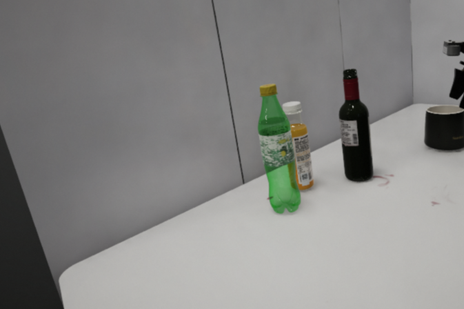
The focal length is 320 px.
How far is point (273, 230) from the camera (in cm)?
56.3
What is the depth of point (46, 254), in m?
0.53
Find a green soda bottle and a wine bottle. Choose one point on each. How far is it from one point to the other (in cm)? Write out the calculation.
Green soda bottle: pixel (278, 142), depth ≈ 56.8 cm
Wine bottle: pixel (353, 121), depth ≈ 64.8 cm
Gap across the image ≈ 16.0 cm
Depth gap = 64.8 − 56.8 = 8.0 cm
Straight-line distance = √(gap across the image² + depth gap²) = √(16.0² + 8.0²) = 17.9 cm
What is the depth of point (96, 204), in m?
0.57
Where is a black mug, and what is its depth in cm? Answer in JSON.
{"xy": [440, 136], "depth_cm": 75.8}
